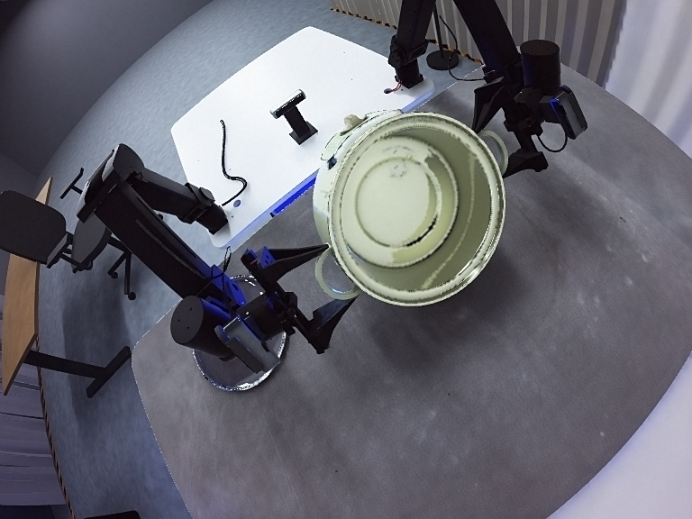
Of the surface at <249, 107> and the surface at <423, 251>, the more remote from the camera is the surface at <249, 107>.
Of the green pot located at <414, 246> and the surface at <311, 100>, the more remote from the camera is the surface at <311, 100>.
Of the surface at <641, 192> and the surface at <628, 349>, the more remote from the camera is the surface at <641, 192>.
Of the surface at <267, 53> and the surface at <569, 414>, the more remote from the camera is the surface at <267, 53>.
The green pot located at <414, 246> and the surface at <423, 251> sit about 2.0 cm from each other.
